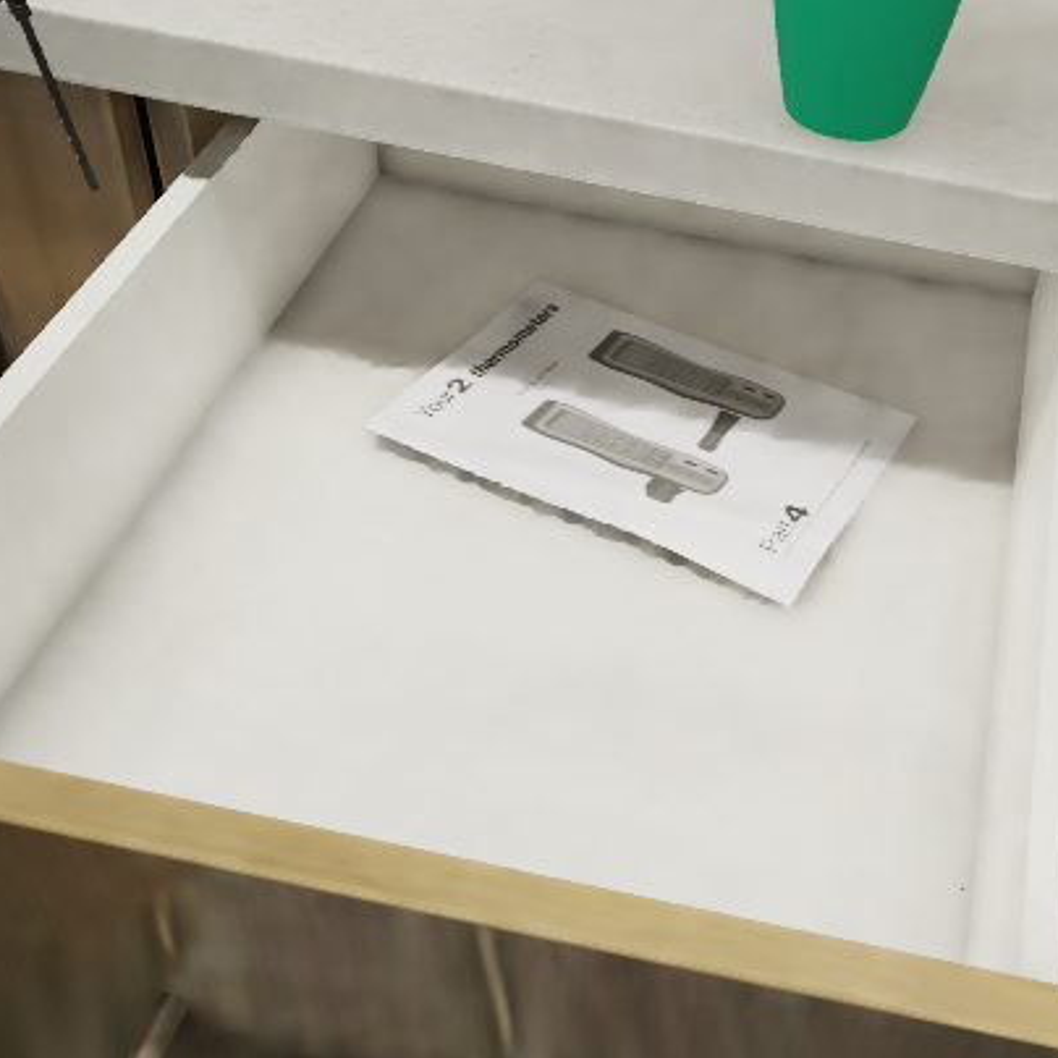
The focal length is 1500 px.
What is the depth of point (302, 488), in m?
0.654
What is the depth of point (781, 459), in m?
0.694
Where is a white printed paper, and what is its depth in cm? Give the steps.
Location: (517, 420)
Edge pixels: (461, 347), (854, 513)
Size in pixels = √((854 - 461)² + (513 - 347)²) = 427 px
Physical size ≈ 20.9 cm
Depth = focal length × physical size / size in pixels = 1500 × 20.9 / 427 = 73.4 cm
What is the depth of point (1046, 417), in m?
0.626
